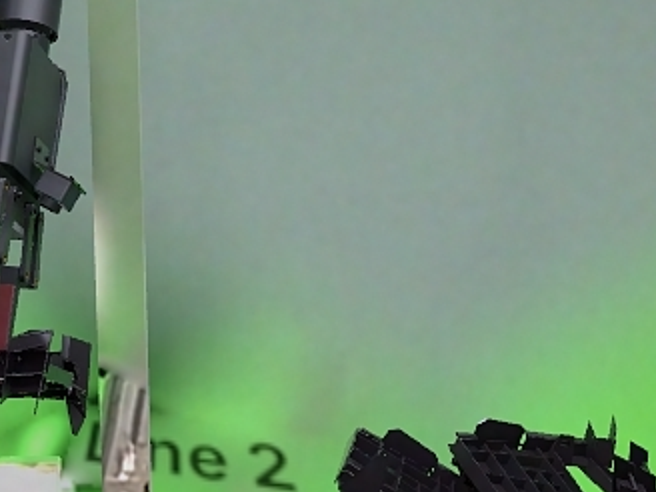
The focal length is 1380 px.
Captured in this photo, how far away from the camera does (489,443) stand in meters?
1.19

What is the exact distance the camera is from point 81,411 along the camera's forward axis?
1.04 metres

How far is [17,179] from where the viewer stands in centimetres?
93.6

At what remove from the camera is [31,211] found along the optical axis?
0.96 m
